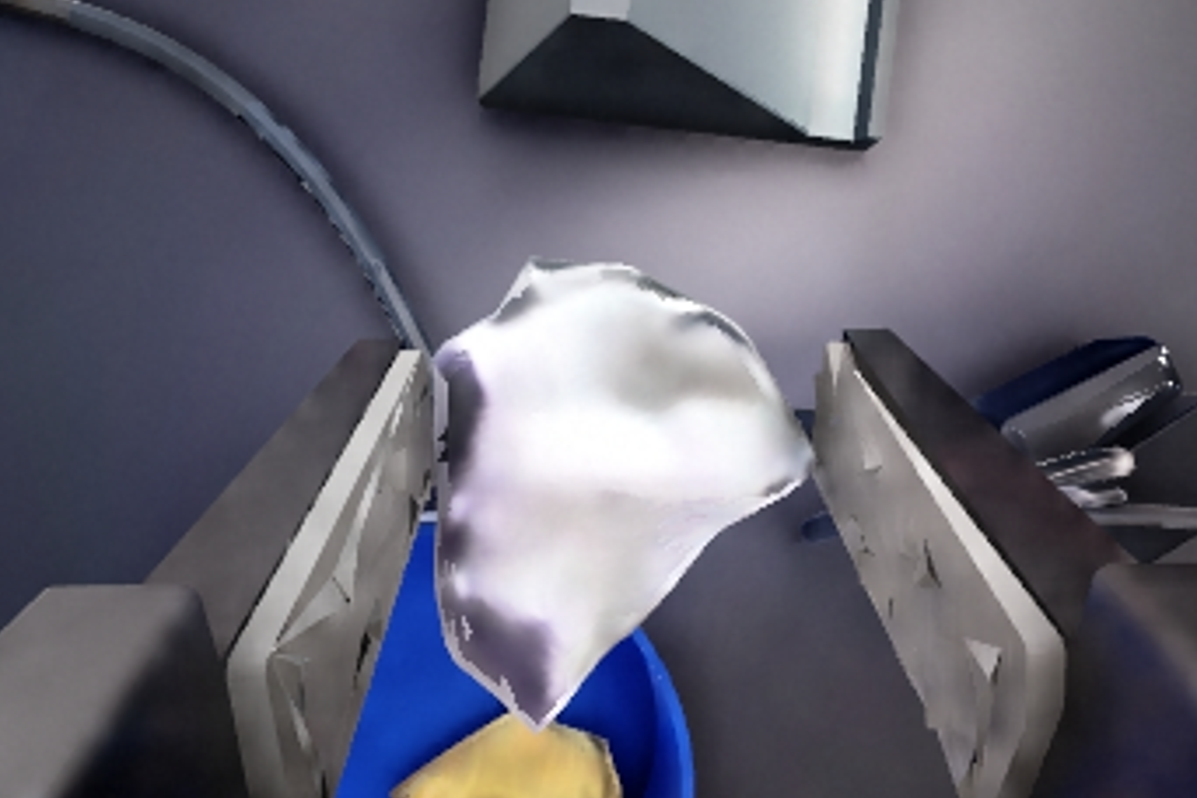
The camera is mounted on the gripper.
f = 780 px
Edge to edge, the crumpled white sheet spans 3.7 cm.
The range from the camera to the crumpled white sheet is 7.1 cm.
